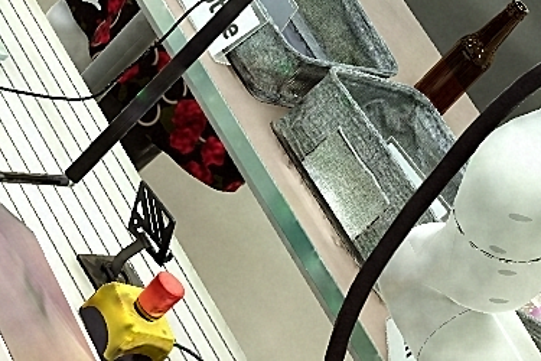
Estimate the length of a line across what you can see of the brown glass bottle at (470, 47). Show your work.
Actual size ≈ 5.5 cm
Opposite edges: (460, 37), (490, 67)
Apparent size = √((490 − 460)² + (67 − 37)²) = 42 px
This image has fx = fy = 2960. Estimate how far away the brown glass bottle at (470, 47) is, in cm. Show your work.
Depth = focal length × actual size ÷ apparent size = 2960 × 5.5 ÷ 42 = 387.6 cm
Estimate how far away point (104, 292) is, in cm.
317.8
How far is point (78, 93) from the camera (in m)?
3.574
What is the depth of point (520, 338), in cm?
289.7
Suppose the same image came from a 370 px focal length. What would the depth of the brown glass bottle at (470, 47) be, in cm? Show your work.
Depth = focal length × actual size ÷ apparent size = 370 × 5.5 ÷ 42 = 48.5 cm
